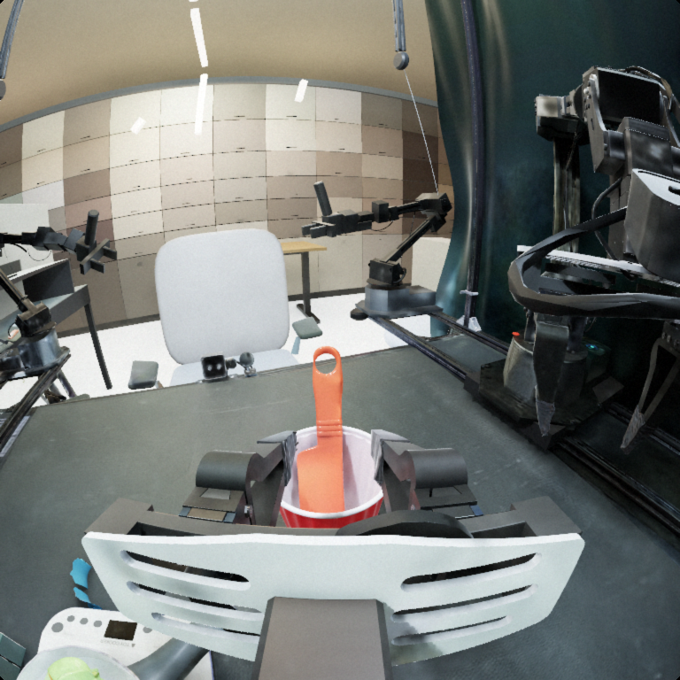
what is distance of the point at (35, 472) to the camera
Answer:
30.4cm
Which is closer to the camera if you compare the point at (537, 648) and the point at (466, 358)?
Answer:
the point at (537, 648)
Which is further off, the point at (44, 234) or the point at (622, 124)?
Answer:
the point at (44, 234)
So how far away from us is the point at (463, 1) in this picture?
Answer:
45.9cm
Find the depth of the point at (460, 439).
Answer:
41.8cm
